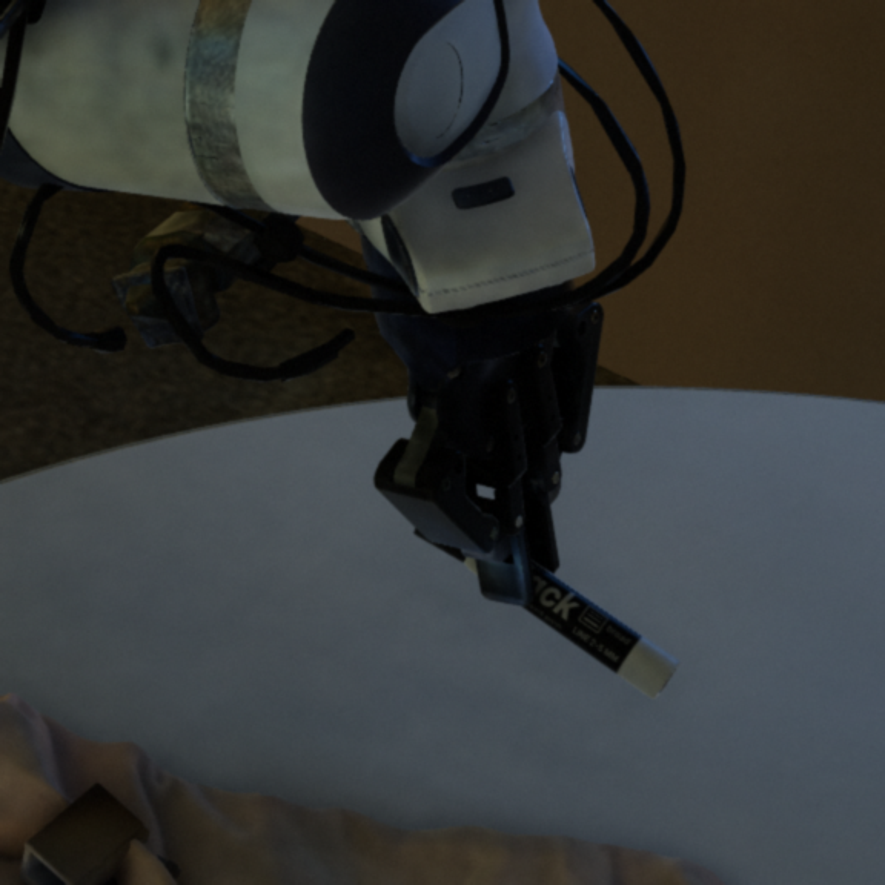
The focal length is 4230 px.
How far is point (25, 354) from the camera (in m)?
2.94
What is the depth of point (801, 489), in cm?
183.8
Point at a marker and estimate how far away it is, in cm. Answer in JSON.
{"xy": [635, 653], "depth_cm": 163.2}
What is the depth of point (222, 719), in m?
1.64
